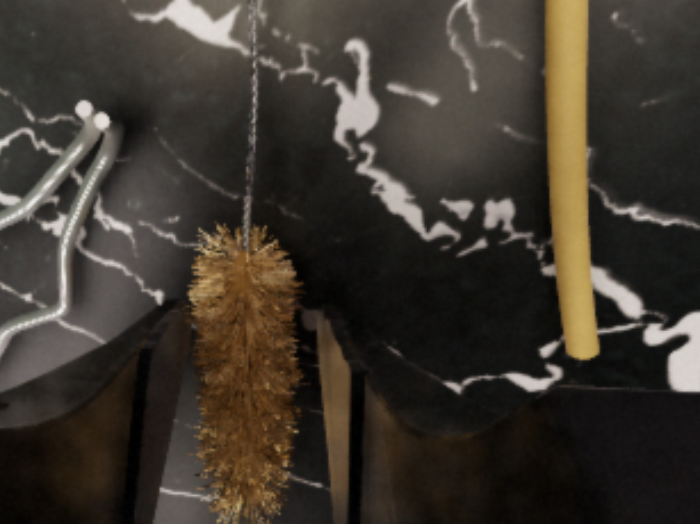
In this picture, how far from the camera is the surface at (445, 42)? (Unit: centimetres) Answer in a sentence.
The depth of the surface at (445, 42) is 11.8 centimetres.

How far are the surface at (306, 424) and the brown test tube brush @ (235, 365) from each other? (Unit: centimetres) Answer in a sentence.
The straight-line distance between the surface at (306, 424) and the brown test tube brush @ (235, 365) is 4.8 centimetres.

What distance is the brown test tube brush @ (235, 365) from the camera at? (Unit: centimetres) Answer in a sentence.
From the viewpoint of this photo, the brown test tube brush @ (235, 365) is 13.3 centimetres away.

Camera-to-surface at (388, 78) range? (Unit: centimetres) Answer in a sentence.
Along the camera's viewing axis, the surface at (388, 78) is 12.2 centimetres out.

I'm trying to tell which is farther from the camera, the surface at (350, 497) or the surface at (306, 424). Answer in a sentence.
Between the surface at (350, 497) and the surface at (306, 424), the one lying at greater depth is the surface at (306, 424).

At what distance from the camera does the surface at (482, 265) appear? (Unit: centimetres) Answer in a sentence.
Measured from the camera, the surface at (482, 265) is 14.4 centimetres away.

